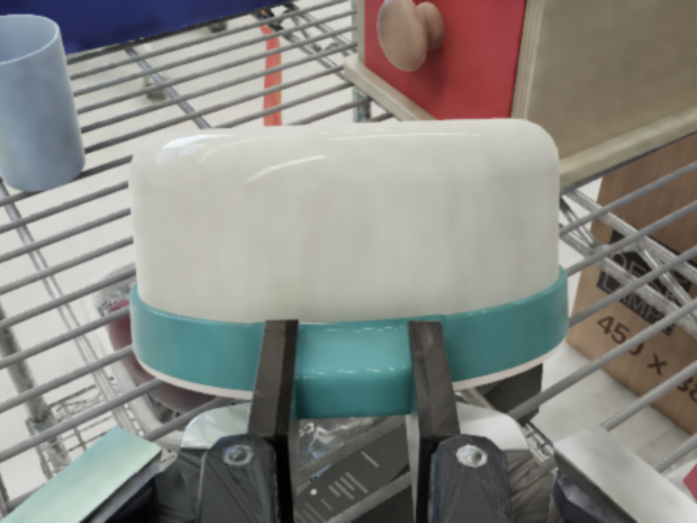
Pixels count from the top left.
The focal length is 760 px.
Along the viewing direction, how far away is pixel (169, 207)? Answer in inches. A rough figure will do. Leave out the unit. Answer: 7
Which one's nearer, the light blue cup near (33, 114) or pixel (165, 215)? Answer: pixel (165, 215)
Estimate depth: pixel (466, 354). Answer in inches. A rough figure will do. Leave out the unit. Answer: 7
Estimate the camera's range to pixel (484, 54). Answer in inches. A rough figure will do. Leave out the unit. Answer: 13
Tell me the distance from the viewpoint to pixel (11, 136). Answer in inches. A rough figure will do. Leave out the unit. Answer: 13
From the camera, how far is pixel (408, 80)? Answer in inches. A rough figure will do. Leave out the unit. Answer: 15
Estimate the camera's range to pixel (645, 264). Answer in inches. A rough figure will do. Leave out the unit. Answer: 41
